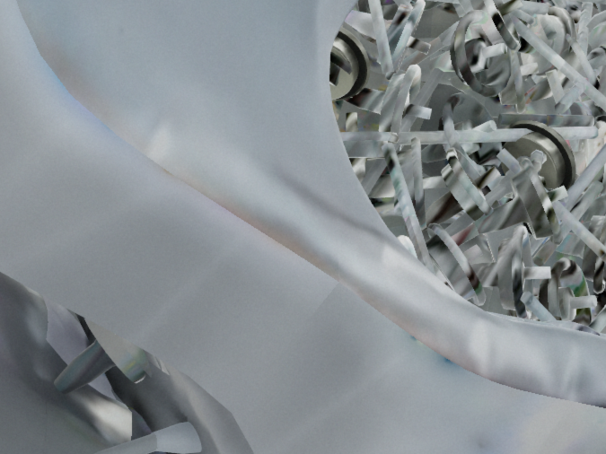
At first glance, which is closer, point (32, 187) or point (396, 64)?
point (32, 187)

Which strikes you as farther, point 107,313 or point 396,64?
point 396,64

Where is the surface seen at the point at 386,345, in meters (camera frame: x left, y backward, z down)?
(-0.020, -0.408, 0.028)

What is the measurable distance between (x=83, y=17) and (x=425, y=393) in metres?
0.127

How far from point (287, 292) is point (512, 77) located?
0.906 feet

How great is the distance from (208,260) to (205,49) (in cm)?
4.7

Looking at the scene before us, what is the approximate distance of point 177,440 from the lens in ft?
1.442

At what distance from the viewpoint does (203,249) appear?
0.379m

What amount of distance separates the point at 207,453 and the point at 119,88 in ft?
0.375

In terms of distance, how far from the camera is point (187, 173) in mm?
374

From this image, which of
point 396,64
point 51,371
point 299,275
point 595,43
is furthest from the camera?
point 595,43

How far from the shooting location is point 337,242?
0.401m

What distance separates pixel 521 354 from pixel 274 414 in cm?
7.5

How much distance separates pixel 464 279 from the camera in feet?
1.878

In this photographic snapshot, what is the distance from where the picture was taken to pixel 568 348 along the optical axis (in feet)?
1.506

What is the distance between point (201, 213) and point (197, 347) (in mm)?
31

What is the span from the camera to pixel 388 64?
0.619 m

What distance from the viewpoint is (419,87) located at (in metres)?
0.631

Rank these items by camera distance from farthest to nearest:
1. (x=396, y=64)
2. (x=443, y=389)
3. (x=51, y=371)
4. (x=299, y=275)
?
1. (x=396, y=64)
2. (x=51, y=371)
3. (x=443, y=389)
4. (x=299, y=275)

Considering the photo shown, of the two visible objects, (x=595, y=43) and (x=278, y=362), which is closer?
(x=278, y=362)

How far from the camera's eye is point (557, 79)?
25.76 inches

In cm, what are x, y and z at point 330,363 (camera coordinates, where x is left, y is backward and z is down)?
(-0.6, -40.2, 3.2)

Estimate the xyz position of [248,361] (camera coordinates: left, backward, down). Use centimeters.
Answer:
(1.2, -39.3, 3.0)
